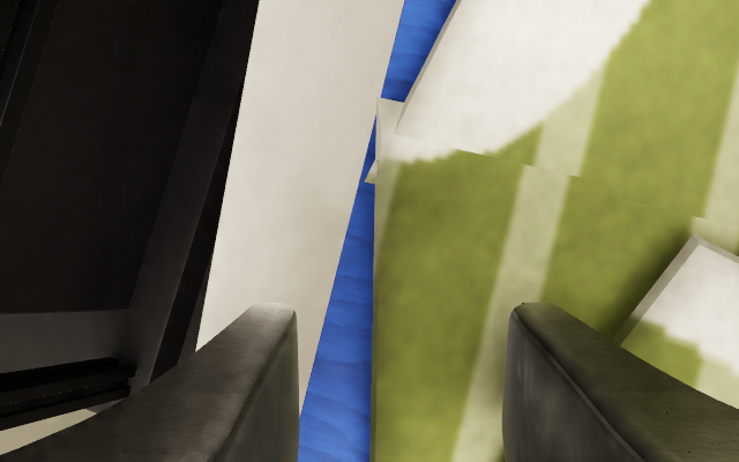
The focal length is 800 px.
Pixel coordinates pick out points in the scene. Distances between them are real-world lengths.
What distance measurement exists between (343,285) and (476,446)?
0.033 meters

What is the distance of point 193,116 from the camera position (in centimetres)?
75.8

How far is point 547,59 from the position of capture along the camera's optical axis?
0.124m

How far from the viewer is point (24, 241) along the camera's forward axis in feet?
1.856

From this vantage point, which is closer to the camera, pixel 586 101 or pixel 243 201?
pixel 586 101

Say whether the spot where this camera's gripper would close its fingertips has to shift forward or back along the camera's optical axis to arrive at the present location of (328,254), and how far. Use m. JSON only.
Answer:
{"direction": "forward", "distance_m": 0.100}

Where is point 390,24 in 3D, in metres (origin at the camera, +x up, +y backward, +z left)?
(0.055, -0.215, -0.006)

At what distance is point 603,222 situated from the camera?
0.121 metres

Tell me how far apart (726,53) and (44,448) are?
10.6 cm

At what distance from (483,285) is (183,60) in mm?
641

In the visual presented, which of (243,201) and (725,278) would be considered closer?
(725,278)

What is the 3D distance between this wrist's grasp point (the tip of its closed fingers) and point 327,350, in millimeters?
22

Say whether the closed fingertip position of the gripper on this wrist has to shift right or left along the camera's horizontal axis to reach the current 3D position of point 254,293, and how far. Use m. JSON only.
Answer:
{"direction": "left", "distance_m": 0.035}

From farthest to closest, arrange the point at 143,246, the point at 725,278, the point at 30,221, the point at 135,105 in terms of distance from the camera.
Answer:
the point at 143,246
the point at 135,105
the point at 30,221
the point at 725,278

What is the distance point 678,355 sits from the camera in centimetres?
11.3

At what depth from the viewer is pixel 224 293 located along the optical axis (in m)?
0.217

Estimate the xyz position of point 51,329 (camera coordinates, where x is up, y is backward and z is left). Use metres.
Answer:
(-0.094, -0.765, 0.303)

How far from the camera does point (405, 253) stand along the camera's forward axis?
0.410 feet

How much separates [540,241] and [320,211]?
0.100 meters

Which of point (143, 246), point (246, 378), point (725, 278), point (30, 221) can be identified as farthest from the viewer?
point (143, 246)

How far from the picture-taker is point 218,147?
751mm

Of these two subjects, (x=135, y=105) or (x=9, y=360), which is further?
(x=9, y=360)

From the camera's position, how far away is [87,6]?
55.8 centimetres

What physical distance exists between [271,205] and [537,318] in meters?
0.128

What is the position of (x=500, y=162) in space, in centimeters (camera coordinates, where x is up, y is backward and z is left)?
(1.1, -12.4, -2.0)

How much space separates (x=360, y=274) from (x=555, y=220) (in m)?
0.032

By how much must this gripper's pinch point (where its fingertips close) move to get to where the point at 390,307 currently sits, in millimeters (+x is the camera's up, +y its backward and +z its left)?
(6, -12, 1)
